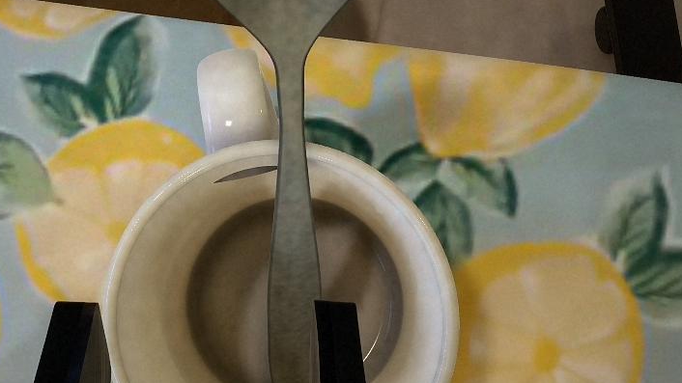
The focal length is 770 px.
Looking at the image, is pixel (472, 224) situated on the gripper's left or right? right
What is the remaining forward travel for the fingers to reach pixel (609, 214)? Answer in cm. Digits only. 11.3
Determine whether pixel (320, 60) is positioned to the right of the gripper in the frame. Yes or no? yes
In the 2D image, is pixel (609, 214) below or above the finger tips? above
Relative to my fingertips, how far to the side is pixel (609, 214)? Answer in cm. 13.1 right
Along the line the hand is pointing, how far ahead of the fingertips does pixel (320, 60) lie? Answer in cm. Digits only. 16.2
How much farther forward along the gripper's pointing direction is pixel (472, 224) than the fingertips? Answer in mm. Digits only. 113
